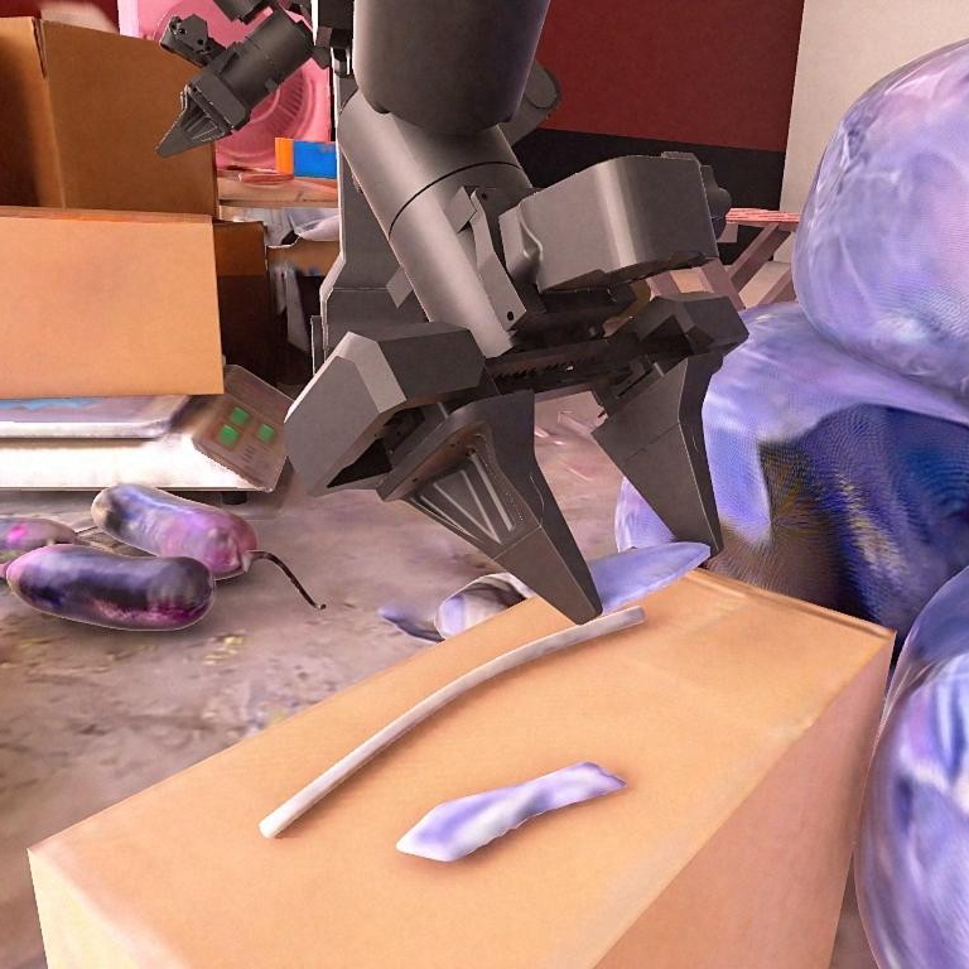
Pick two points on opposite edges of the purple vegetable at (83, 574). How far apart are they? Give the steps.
Real size ≈ 5.7 cm
Endpoints: (78, 621), (87, 546)
Size in the image = √((87 − 78)² + (621 − 546)²) = 76 px
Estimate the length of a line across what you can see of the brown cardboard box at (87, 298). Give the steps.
Real size ≈ 18.0 cm
Endpoints: (87, 209), (87, 397)
Size in the image = 397 − 209 = 188 px
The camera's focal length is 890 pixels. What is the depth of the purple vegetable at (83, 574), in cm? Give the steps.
Distance = focal length × real size / size in the image = 890 × 5.7 / 76 = 66.8 cm
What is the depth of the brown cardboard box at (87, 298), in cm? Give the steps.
Distance = focal length × real size / size in the image = 890 × 18.0 / 188 = 85.2 cm
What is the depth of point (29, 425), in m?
0.782
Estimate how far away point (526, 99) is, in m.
1.073
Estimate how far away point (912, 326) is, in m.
0.494
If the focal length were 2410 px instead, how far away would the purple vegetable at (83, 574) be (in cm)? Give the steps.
Distance = focal length × real size / size in the image = 2410 × 5.7 / 76 = 180.8 cm
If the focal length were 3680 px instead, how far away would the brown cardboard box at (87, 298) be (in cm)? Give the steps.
Distance = focal length × real size / size in the image = 3680 × 18.0 / 188 = 352.3 cm
